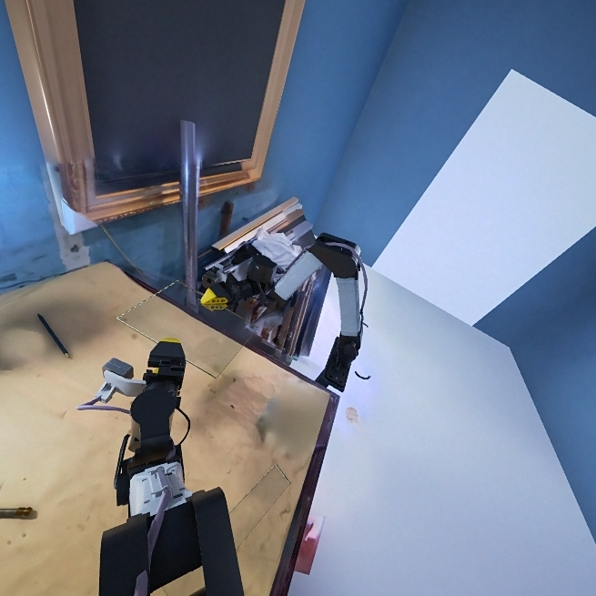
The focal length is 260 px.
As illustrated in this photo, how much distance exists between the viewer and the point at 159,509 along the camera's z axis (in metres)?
0.225

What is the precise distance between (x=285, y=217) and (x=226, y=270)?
77.2 centimetres

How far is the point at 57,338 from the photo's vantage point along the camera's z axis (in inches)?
23.86

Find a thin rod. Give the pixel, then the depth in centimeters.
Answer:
(18, 511), 39.6 centimeters

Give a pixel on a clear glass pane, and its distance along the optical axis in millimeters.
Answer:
(163, 313), 625 millimeters

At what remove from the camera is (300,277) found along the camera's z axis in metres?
0.720

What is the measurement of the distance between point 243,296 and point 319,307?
1350 millimetres

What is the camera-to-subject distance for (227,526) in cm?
21.6

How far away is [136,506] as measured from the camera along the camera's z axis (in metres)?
0.310

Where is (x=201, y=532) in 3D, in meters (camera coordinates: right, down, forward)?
(-0.078, 0.193, 0.207)

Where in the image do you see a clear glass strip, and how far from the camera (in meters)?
(263, 489), 0.535 meters

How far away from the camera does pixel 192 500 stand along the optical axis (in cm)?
22.9

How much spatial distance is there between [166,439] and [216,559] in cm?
21.2

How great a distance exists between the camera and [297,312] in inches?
73.62

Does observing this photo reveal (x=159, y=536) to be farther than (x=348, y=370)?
No

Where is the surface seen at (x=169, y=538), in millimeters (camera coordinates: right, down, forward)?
(-111, 209, 220)

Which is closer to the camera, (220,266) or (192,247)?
(220,266)

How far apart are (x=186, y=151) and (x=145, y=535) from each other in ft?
3.015

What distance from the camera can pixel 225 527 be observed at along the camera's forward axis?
0.705 feet

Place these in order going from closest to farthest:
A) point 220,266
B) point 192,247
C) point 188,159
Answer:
point 220,266 → point 188,159 → point 192,247

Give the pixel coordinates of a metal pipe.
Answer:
(191,263)
